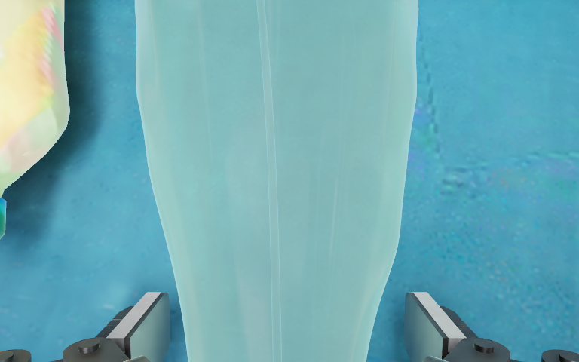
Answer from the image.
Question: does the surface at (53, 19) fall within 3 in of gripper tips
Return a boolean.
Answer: False

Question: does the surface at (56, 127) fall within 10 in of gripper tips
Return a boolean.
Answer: True

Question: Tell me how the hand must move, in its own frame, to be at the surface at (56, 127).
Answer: Left by 3.5 in, then up by 2.7 in, then forward by 0.5 in

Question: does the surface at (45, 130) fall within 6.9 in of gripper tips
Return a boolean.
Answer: True

